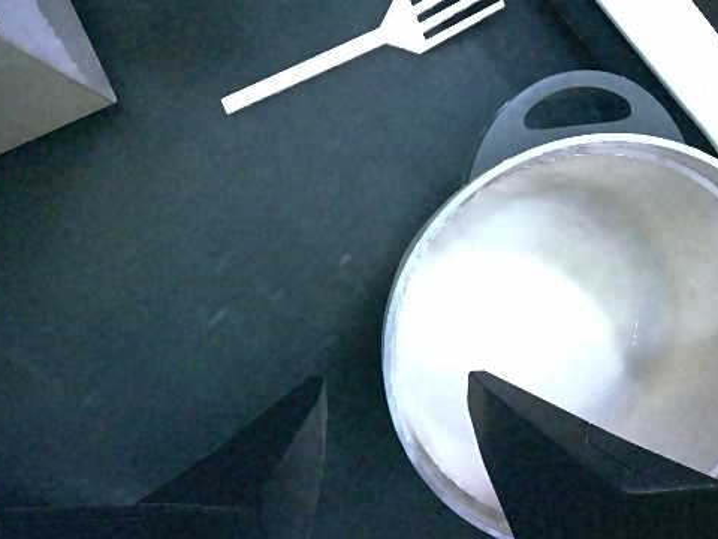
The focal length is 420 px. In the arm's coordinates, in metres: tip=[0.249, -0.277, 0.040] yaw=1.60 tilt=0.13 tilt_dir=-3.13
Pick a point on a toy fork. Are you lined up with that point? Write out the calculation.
Toy fork: at (401, 20)
Where the gripper would land: (392, 375)
Offset right in the picture ≈ 0.009 m
Offset up in the picture ≈ 0.117 m
Picture right, in the arm's axes = (cos(yaw), sin(yaw)) = (cos(1.60), sin(1.60)) = (-0.029, 1.000)
Picture up, in the arm's axes = (-sin(yaw), cos(yaw)) = (-1.000, -0.029)
Move = offset right * picture right + offset up * picture up = 0.009 * (-0.029, 1.000) + 0.117 * (-1.000, -0.029) = (-0.117, 0.006) m
Target = tip + move = (0.249, -0.277) + (-0.117, 0.006) = (0.132, -0.271) m
Length of the move = sqrt((-0.117)^2 + 0.006^2) = 0.117 m
Lined up (within 0.02 m)? 0.117 >= 0.02, so no
